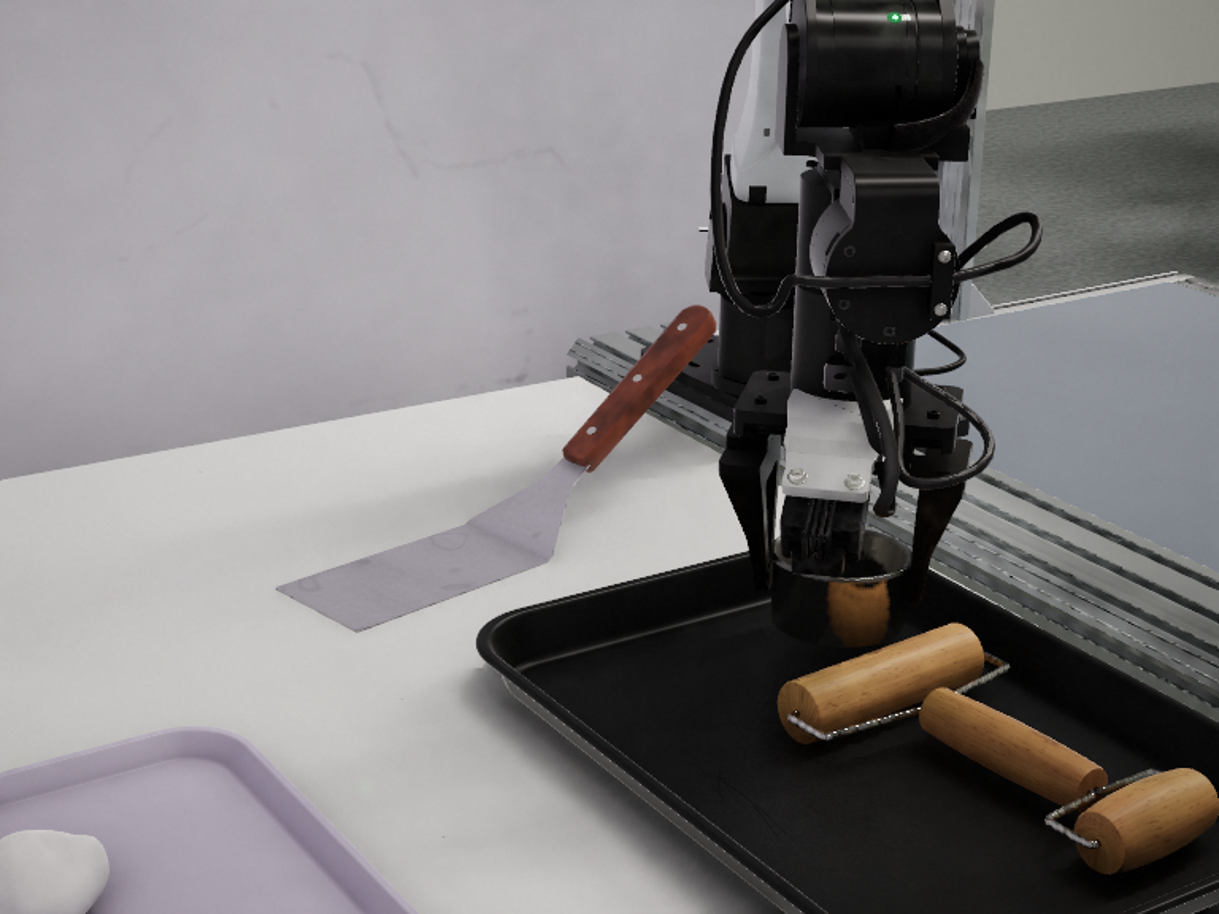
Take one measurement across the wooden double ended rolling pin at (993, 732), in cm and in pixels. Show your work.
True size ≈ 17.7 cm
Opposite edges: (837, 664), (1210, 826)
Apparent size = √((1210 − 837)² + (826 − 664)²) = 407 px
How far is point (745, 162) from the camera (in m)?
1.19
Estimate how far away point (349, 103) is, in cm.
129.1
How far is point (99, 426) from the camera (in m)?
1.26
